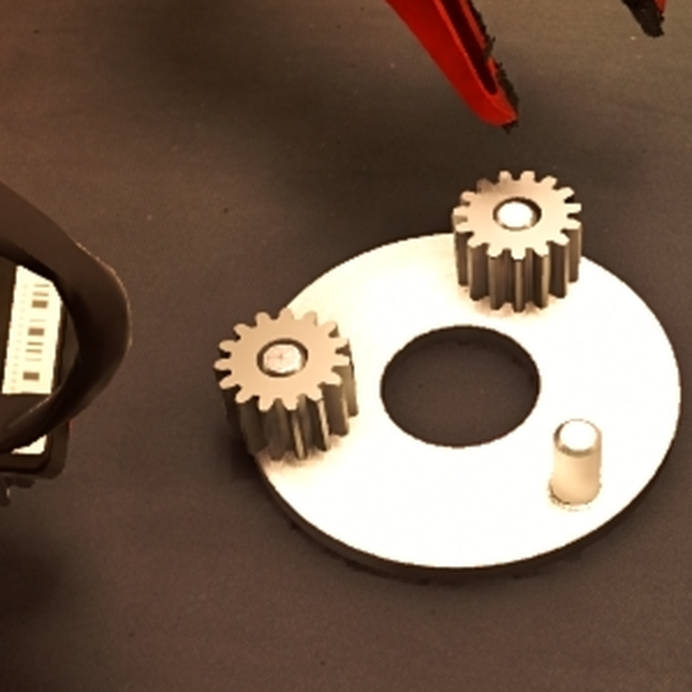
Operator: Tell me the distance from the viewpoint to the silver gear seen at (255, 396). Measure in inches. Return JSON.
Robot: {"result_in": 17}
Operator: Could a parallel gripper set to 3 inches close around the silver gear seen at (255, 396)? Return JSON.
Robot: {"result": true}
